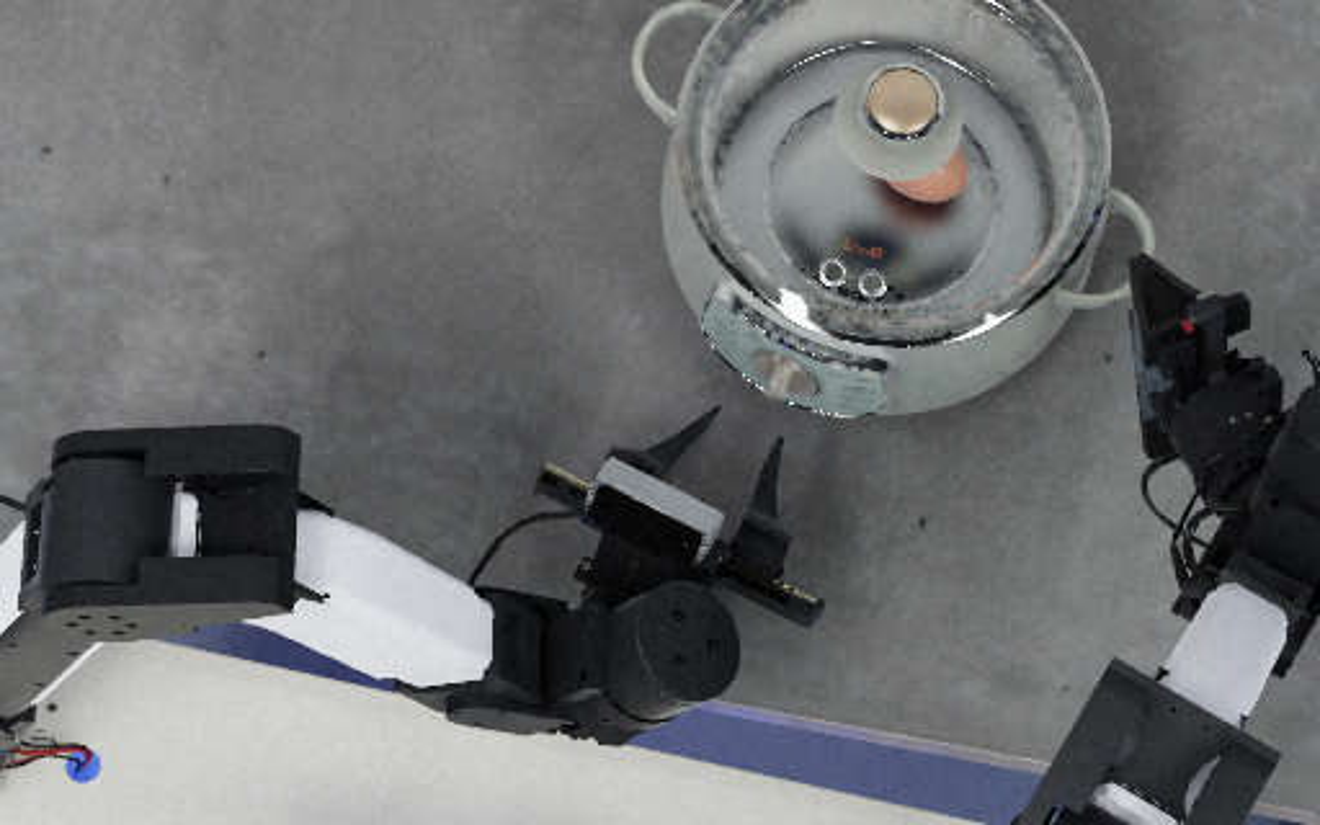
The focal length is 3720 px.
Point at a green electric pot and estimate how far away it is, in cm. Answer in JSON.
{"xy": [790, 362], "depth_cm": 201.7}
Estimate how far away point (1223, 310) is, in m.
1.893
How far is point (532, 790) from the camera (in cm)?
204.5
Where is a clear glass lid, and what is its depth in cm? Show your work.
Location: (815, 186)
Edges: (678, 174), (1107, 174)
Span in pixels = 1107 - 678 = 429 px
True span ≈ 23.3 cm
Distance = focal length * true span / span in pixels = 3720 * 23.3 / 429 = 202.0 cm
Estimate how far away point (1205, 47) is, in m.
2.194
